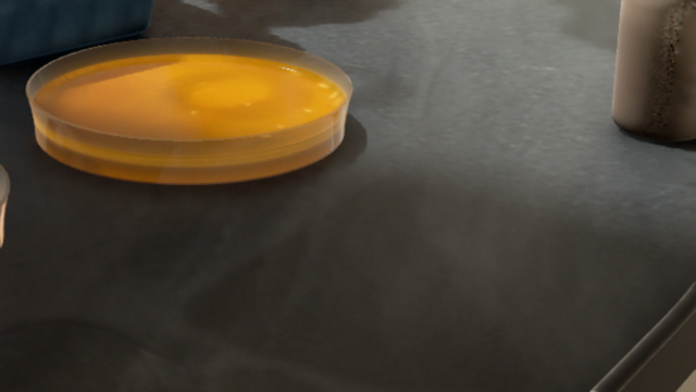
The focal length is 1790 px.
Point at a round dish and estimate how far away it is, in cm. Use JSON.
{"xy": [131, 117], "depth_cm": 61.3}
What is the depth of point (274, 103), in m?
0.629
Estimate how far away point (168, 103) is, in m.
0.626
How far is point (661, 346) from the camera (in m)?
0.473
